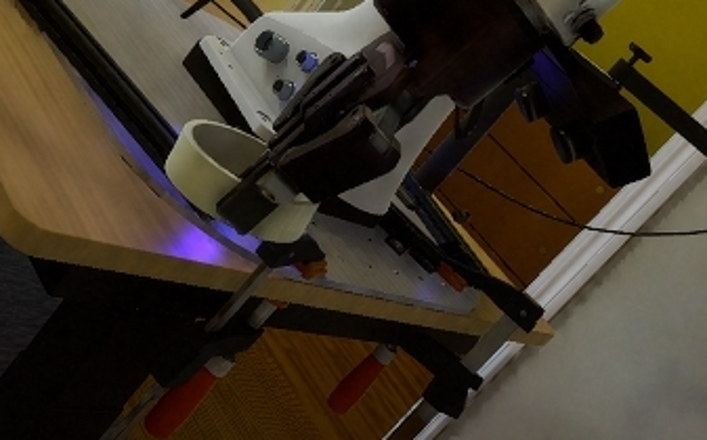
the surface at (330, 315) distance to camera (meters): 0.807
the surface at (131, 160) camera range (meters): 0.645
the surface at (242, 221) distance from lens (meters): 0.502
